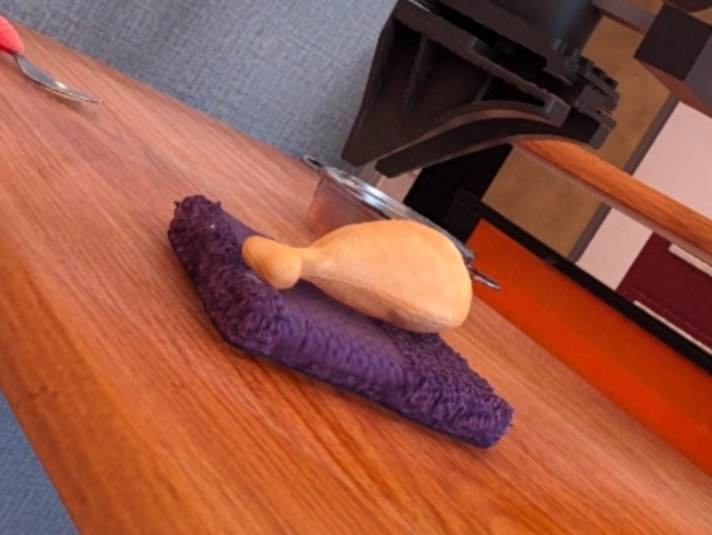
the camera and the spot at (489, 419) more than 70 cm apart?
nope
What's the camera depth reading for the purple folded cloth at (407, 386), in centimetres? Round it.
32 cm
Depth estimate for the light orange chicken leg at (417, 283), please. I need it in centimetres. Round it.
34 cm
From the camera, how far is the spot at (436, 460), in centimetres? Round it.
30 cm
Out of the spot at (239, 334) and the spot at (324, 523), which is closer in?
the spot at (324, 523)
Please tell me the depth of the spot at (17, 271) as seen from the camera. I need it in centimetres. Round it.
26 cm
